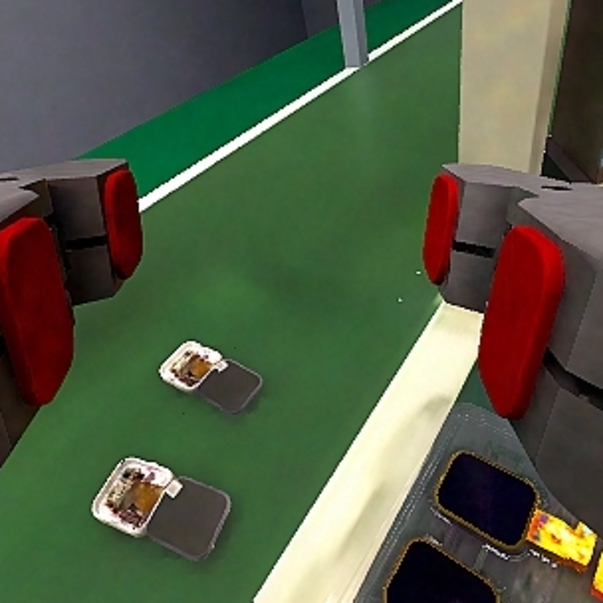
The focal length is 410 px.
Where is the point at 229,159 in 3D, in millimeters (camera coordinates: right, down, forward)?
(-125, -239, 655)

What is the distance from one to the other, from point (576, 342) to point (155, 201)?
0.614 metres

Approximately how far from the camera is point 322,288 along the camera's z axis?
364mm

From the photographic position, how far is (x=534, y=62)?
0.707 ft

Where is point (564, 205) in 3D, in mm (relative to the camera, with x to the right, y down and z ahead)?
(44, -17, 72)

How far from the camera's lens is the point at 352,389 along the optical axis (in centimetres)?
28.0

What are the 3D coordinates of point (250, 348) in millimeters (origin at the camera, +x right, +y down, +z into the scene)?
(-44, 35, 328)

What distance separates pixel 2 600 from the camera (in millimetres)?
225

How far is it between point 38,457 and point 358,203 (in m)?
0.379

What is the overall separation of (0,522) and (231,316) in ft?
0.689

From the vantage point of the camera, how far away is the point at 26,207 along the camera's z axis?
6.8 centimetres

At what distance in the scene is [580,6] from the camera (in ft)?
0.802

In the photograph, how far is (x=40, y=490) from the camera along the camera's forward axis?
27.0 centimetres

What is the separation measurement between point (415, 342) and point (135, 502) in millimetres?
207

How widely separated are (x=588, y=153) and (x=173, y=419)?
322 millimetres

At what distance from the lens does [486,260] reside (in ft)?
0.356

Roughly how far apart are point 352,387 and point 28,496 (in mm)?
228

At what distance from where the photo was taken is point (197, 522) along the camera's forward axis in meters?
0.227
